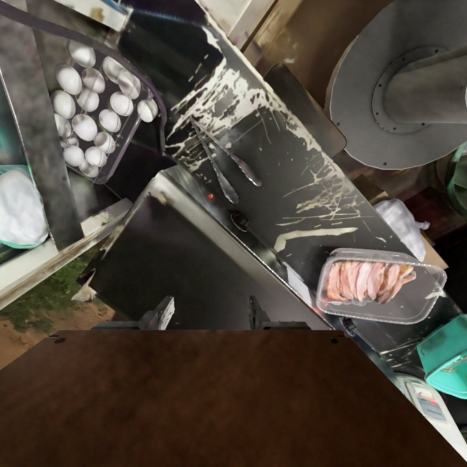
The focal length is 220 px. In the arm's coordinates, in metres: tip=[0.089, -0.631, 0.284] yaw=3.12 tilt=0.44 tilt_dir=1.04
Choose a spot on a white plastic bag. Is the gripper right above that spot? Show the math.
White plastic bag: at (15, 209)
Where the gripper would land: (257, 185)
Offset right in the image ≈ -0.325 m
Offset up in the image ≈ 0.026 m (measured in the arm's xy plane; from this camera angle, the point appears below the landing spot)
Image right, in the arm's axes = (cos(yaw), sin(yaw)) = (cos(3.12), sin(3.12)) = (-1.000, 0.022)
Image up, in the arm's axes = (-sin(yaw), cos(yaw)) = (-0.022, -1.000)
Move = offset right × image right + offset up × image up = -0.325 × (-1.000, 0.022) + 0.026 × (-0.022, -1.000) = (0.324, -0.033) m
New position = tip + move = (0.089, -0.631) + (0.324, -0.033) = (0.413, -0.664) m
Length of the move = √(0.324² + (-0.033)²) = 0.326 m
Lined up (within 0.02 m)? 0.326 ≥ 0.02, so no
